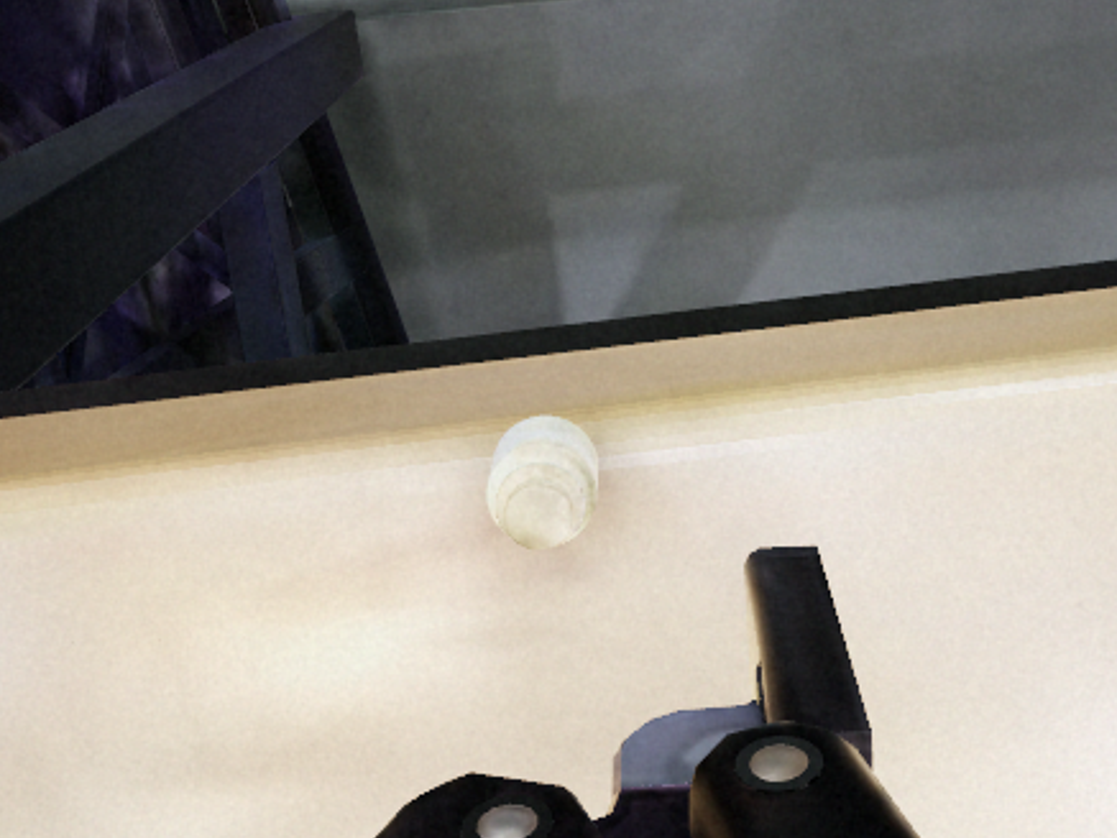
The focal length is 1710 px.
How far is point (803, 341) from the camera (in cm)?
25.3
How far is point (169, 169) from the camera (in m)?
0.68
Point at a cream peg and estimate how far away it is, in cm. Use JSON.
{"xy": [558, 463], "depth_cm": 21.4}
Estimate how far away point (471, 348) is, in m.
0.34
